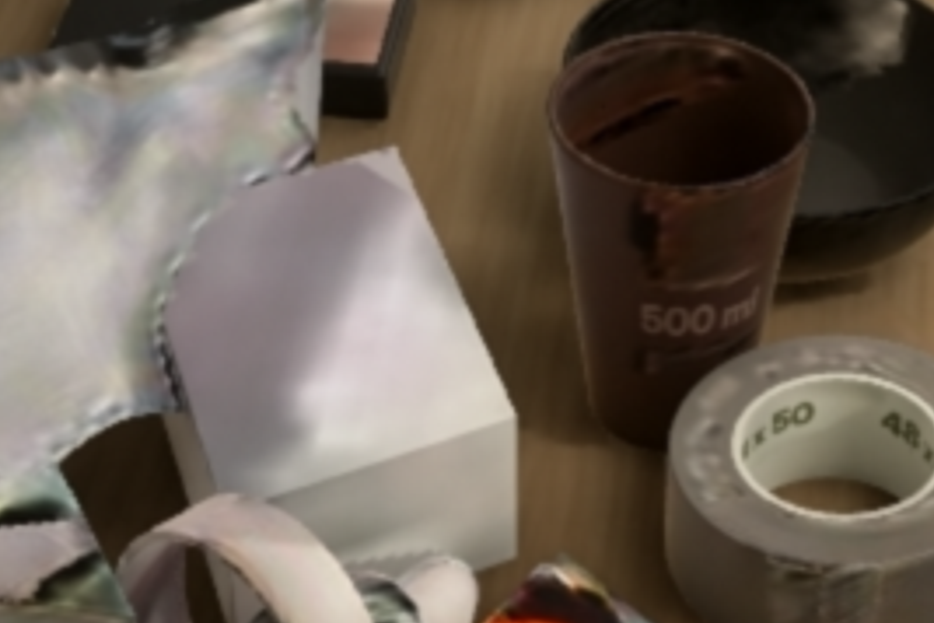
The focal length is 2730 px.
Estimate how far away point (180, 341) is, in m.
0.912
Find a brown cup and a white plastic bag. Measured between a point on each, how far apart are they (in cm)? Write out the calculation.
Brown cup: at (652, 208), depth ≈ 89.5 cm
White plastic bag: at (61, 173), depth ≈ 93.9 cm
Difference across the image ≈ 20.7 cm
Depth difference = 93.9 − 89.5 = 4.4 cm
Total distance = √(difference across the image² + depth difference²) = √(20.7² + 4.4²) = 21.2 cm
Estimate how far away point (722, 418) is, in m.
0.933
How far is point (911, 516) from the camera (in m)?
0.901
